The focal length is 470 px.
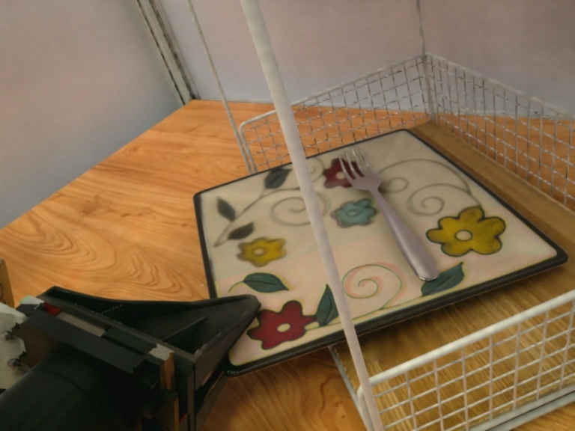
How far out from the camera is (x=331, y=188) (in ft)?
1.336

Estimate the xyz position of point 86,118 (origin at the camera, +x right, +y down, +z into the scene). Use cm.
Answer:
(-31.4, -15.1, 73.1)

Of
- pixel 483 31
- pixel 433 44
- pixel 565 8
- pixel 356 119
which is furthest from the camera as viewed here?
pixel 356 119

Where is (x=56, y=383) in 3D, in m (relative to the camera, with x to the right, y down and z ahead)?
(-0.103, 0.075, 0.209)

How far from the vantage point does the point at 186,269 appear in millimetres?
422

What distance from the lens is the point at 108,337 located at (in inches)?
9.14

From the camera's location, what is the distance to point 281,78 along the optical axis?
4.37 inches

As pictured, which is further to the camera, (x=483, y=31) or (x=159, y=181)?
(x=159, y=181)

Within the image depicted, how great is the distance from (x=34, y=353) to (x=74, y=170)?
1.825ft

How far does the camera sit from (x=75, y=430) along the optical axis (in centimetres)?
20.0

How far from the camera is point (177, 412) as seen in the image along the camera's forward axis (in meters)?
0.220

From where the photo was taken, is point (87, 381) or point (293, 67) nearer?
point (87, 381)

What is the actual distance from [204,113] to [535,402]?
1.975 ft

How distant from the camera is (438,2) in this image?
48.4 cm

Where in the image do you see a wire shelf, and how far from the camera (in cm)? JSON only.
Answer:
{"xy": [392, 372], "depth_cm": 19.1}

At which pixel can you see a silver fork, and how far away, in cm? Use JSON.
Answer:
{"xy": [403, 235], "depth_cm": 32.4}

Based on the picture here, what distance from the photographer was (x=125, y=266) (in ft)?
1.491

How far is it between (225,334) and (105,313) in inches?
2.55

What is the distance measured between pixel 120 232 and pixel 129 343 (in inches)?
11.90
